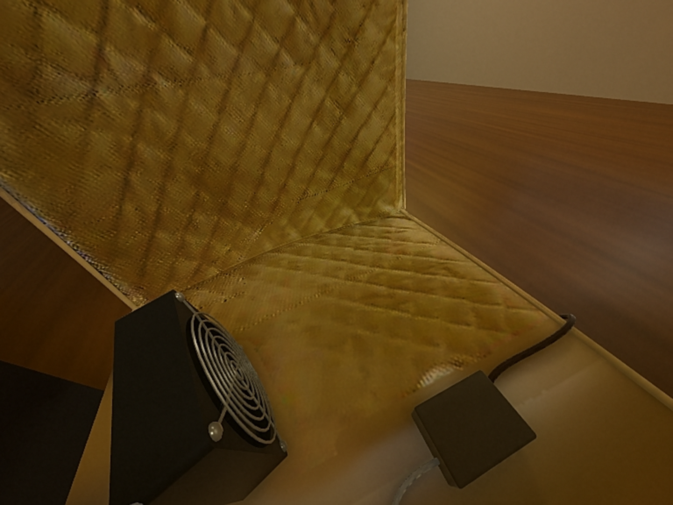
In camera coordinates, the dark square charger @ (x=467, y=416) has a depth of 14.8 cm.
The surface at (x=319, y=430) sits 17.7 cm from the camera.
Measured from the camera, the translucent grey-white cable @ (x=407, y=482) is 14.2 cm away.
